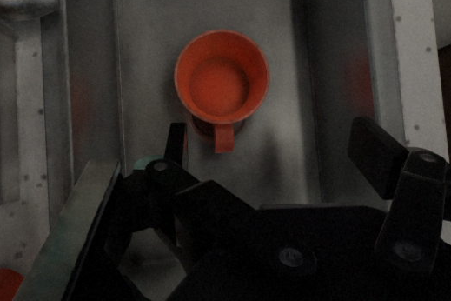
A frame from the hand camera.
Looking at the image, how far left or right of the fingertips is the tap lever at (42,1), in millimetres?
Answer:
From here, 103 millimetres to the left.
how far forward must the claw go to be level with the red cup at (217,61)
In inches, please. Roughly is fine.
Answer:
The red cup at (217,61) is 3 inches ahead.
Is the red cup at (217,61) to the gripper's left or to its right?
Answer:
Left, judging by the image.
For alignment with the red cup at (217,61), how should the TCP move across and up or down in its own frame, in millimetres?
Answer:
Go 21 millimetres to the left and 10 millimetres up.
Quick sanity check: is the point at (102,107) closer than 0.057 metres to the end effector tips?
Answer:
no
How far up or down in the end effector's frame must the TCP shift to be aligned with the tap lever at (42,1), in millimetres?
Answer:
For the arm to point straight at the tap lever at (42,1), its up/down shift in the gripper's frame is 59 millimetres up.
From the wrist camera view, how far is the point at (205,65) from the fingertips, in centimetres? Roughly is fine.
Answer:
The point at (205,65) is 9 centimetres away.
